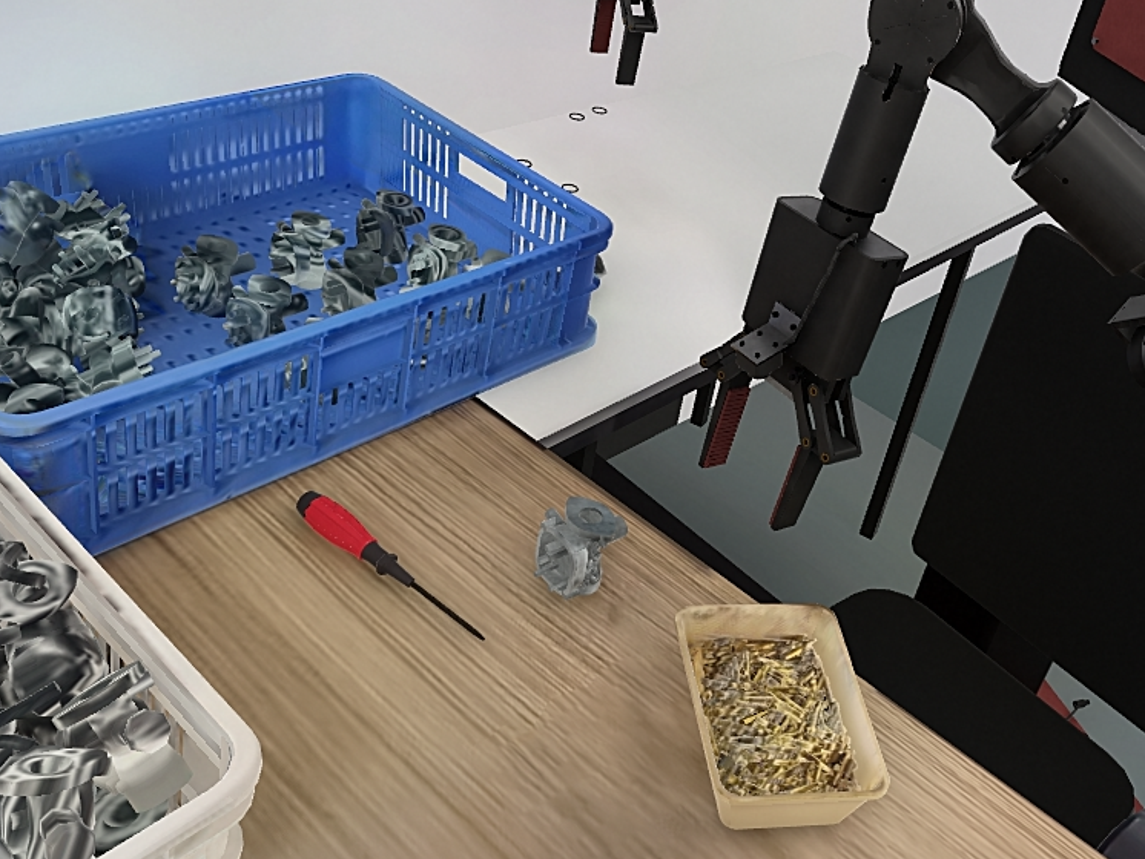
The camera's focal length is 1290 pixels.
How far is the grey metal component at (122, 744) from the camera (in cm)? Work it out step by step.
Real size ~ 7.4 cm
Edge pixels: (90, 687), (157, 805)
Size in pixels = sqrt((157 - 90)**2 + (805 - 687)**2) = 136 px
Depth = focal length * real size / size in pixels = 1290 * 7.4 / 136 = 70.2 cm
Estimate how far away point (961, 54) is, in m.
0.829
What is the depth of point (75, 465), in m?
0.908
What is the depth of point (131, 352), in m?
1.068
